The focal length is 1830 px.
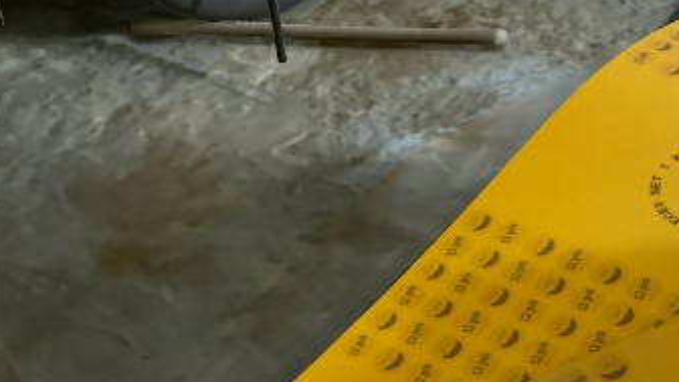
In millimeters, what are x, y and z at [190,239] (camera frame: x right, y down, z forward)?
(-148, 49, 1832)

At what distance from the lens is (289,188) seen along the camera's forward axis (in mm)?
1869

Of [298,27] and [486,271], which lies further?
[298,27]

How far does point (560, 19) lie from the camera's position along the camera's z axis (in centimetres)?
203.2

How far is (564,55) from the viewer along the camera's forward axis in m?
1.975

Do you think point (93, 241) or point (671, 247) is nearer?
point (671, 247)

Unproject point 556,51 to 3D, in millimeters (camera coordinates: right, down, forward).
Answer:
(236, -152, 1983)

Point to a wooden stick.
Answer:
(298, 35)

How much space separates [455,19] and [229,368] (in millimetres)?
574

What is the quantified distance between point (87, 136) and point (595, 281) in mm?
829

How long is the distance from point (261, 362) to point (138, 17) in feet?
2.087

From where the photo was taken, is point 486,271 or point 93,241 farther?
point 93,241

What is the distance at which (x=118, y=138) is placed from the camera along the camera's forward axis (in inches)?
78.23

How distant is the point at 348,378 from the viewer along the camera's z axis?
1.288 metres

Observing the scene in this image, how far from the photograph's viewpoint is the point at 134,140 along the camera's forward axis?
1979 mm

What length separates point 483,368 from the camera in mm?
1276

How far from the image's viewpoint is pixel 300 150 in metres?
1.917

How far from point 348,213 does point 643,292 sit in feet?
1.845
